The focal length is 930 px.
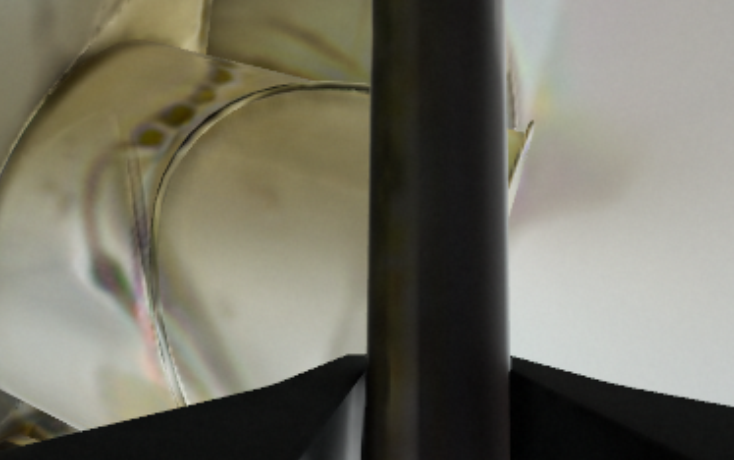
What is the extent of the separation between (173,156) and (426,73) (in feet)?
1.09

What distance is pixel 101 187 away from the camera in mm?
420

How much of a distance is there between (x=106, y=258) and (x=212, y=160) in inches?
2.50

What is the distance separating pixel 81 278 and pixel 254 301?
8.2 centimetres

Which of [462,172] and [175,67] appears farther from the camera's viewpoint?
[175,67]

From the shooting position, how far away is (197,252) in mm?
404

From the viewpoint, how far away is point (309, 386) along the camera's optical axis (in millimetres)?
77

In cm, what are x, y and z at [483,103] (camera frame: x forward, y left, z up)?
(8.5, -1.1, 1.2)

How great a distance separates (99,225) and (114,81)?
0.260ft

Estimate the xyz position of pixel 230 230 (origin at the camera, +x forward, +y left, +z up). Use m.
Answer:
(0.404, 0.059, 0.000)

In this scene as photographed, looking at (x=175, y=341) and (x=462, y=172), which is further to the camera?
(x=175, y=341)

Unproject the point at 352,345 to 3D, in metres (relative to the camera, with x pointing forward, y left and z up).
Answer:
(0.384, 0.006, -0.047)

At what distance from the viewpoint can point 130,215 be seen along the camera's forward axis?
1.358ft

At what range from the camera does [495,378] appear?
0.09 metres

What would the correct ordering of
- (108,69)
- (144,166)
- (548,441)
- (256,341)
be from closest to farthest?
(548,441)
(256,341)
(144,166)
(108,69)

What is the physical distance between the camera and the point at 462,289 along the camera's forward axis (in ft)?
0.28

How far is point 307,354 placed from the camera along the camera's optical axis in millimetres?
389

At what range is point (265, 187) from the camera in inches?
16.16

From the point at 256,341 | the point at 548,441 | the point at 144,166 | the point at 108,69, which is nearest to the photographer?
the point at 548,441

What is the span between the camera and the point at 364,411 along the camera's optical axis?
93 mm

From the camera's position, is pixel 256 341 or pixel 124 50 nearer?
pixel 256 341

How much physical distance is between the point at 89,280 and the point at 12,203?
5.3 cm

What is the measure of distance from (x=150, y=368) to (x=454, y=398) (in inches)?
13.68
